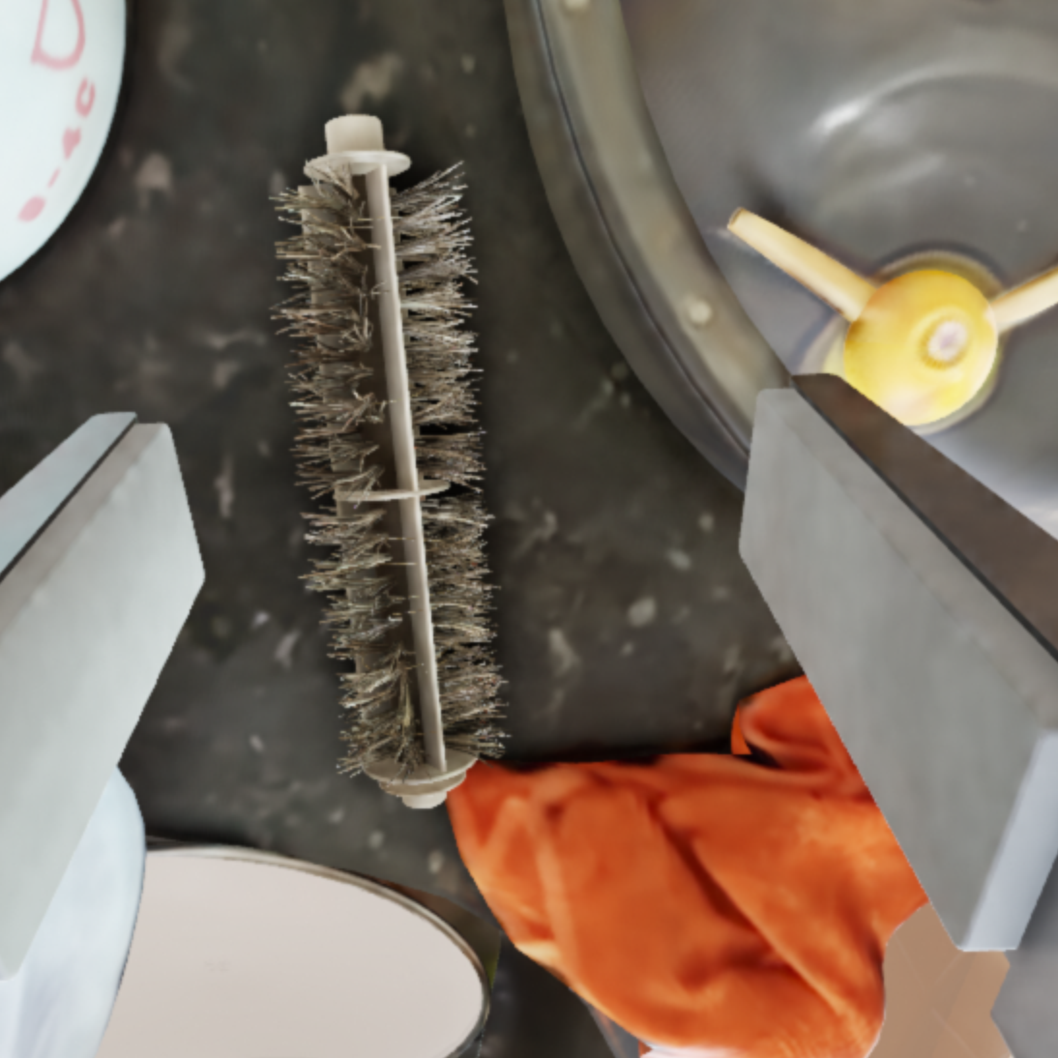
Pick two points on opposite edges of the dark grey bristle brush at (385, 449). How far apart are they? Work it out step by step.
Physical span ≈ 17.0 cm
Endpoints: (359, 114), (414, 808)
Span in the image = √((414 - 359)² + (808 - 114)²) = 696 px
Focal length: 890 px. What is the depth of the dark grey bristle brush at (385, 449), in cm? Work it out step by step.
Depth = focal length · physical span / span in the image = 890 · 17.0 / 696 = 21.7 cm
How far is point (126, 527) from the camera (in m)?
0.07
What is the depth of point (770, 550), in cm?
8.1
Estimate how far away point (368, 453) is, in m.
0.22
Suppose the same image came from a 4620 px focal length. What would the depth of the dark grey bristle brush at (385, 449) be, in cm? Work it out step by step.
Depth = focal length · physical span / span in the image = 4620 · 17.0 / 696 = 112.8 cm
